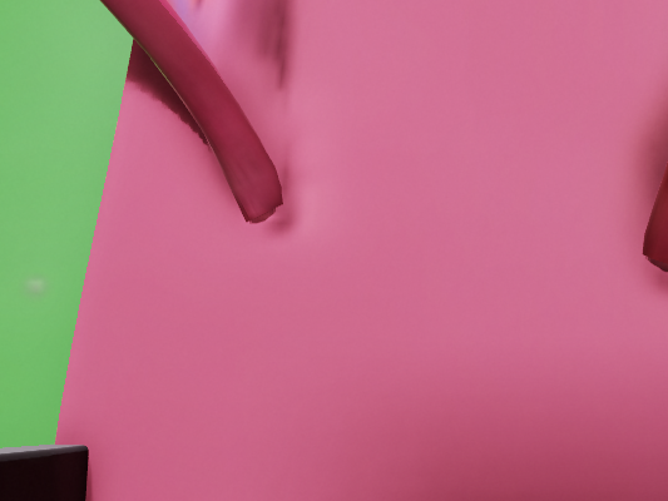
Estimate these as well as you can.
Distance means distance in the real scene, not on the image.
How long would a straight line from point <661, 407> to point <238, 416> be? around 3 cm
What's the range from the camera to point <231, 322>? around 8 cm
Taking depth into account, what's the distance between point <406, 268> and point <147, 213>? around 2 cm
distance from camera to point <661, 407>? around 7 cm
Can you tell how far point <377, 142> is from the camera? around 8 cm
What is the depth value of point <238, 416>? around 7 cm
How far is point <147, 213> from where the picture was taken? around 8 cm
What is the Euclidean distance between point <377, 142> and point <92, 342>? around 3 cm
